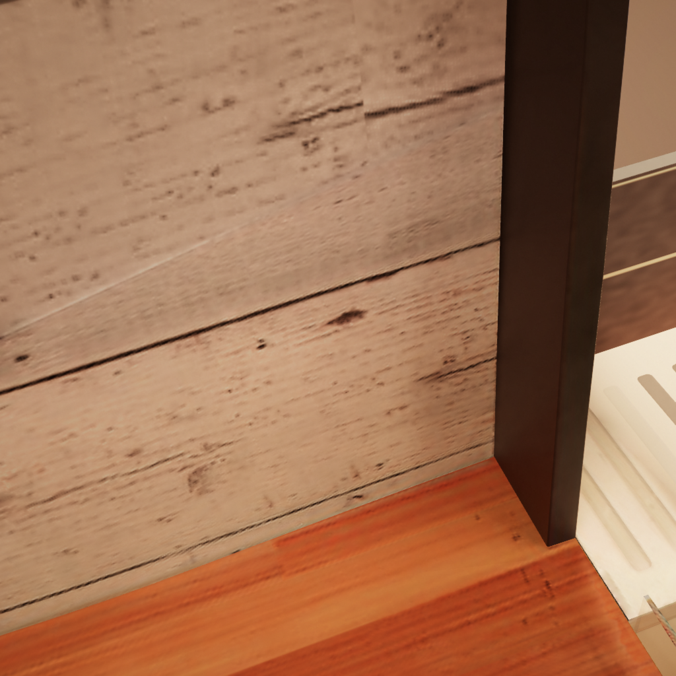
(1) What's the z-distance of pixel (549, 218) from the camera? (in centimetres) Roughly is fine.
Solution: I'd estimate 23 cm.
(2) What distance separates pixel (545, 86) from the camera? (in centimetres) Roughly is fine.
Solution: Close to 21 cm.
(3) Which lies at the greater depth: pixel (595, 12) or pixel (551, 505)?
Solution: Pixel (551, 505), by depth.
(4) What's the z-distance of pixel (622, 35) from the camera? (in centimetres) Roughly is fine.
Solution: Somewhere near 19 cm.
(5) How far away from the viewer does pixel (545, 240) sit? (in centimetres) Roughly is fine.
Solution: It's 24 cm away.
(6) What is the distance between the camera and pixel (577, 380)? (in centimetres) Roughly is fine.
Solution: Around 26 cm.
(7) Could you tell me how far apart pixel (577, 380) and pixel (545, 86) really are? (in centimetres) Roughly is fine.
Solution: ~10 cm
